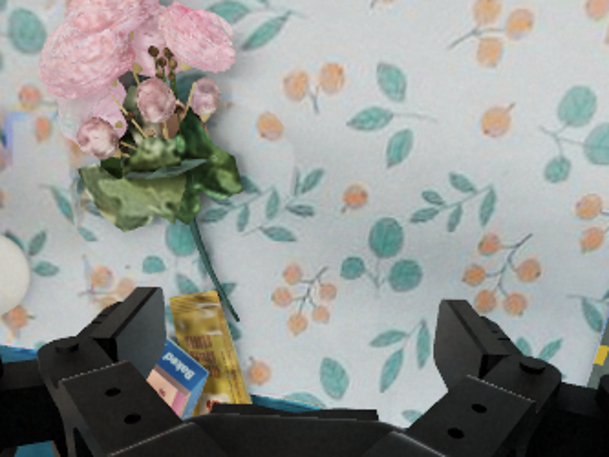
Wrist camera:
Between the pink flower bouquet at (90, 39) and the yellow snack package at (203, 331), the nearer to the camera turns out to be the pink flower bouquet.
Pixel (416, 362) has a depth from the camera of four hundred forty-two millimetres.
The depth of pixel (600, 11) is three hundred eighty-two millimetres.
In this image, the depth of pixel (527, 386) is roughly ninety-four millimetres.
The pink flower bouquet at (90, 39) lies at a distance from pixel (372, 125) of about two hundred seventeen millimetres.
